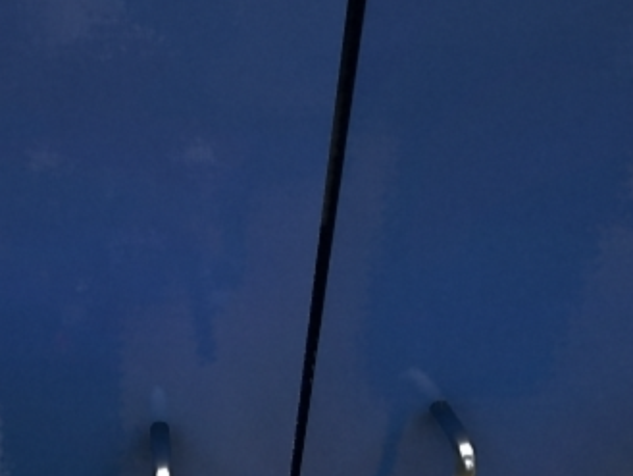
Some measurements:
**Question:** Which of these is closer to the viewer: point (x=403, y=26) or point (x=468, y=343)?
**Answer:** point (x=403, y=26)

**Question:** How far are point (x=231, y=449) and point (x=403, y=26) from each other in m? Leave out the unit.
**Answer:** 0.149

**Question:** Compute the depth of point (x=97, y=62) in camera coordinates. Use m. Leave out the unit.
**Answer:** 0.144

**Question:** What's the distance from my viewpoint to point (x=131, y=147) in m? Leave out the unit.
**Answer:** 0.154

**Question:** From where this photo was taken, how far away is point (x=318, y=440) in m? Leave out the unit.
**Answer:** 0.218

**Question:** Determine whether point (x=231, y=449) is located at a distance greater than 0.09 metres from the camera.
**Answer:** yes

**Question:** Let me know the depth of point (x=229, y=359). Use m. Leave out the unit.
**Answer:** 0.191

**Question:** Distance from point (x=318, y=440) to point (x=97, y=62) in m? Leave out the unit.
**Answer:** 0.153

